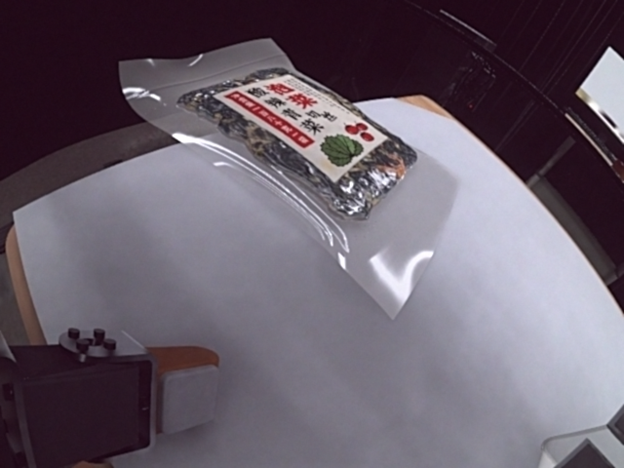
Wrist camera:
Judging by eye, pixel (552, 418) is 15.2 cm from the camera.
Pixel (551, 112) is at a depth of 73.3 cm.
From the camera's viewpoint, the closer of pixel (453, 463) and pixel (61, 121) is pixel (453, 463).
The straight-line distance between pixel (623, 338) and pixel (551, 112) is 80.4 cm.
